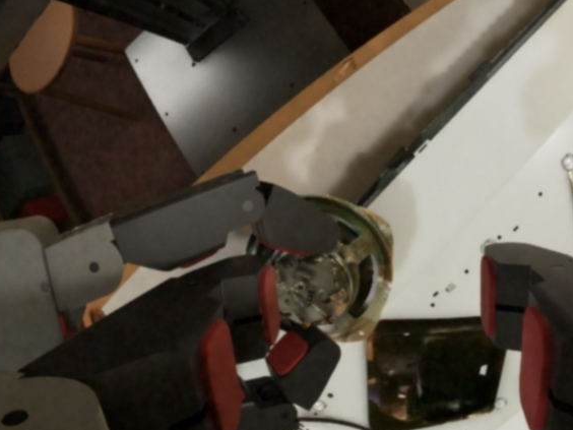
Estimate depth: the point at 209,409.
9.8 centimetres from the camera.
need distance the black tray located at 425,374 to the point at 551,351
It comes to 35.7 centimetres.
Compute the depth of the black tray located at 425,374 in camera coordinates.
Approximately 39.3 centimetres.
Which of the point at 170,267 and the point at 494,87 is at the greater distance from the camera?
The more distant is the point at 494,87.
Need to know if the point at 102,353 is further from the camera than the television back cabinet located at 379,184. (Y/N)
N
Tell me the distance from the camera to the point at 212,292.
Somewhere near 13.8 centimetres.
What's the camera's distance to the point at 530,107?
Looks like 30.6 centimetres.
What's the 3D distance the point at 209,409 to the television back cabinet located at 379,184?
It's about 26.8 centimetres.
